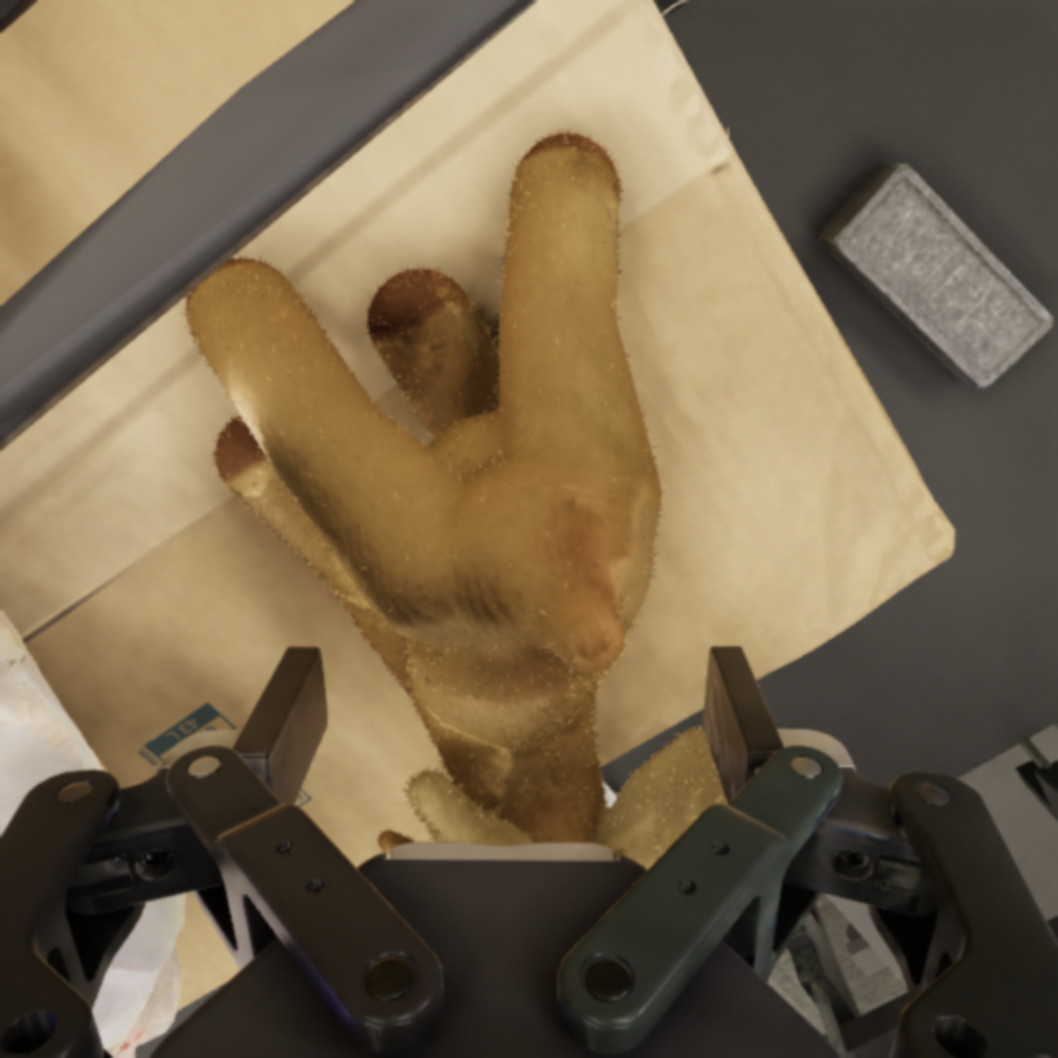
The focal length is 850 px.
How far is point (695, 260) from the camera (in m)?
0.217
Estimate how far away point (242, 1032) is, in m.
0.101
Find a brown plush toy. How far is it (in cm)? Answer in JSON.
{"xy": [488, 529], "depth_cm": 15.6}
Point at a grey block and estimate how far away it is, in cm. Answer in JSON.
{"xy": [933, 265], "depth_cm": 44.6}
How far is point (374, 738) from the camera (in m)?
0.280
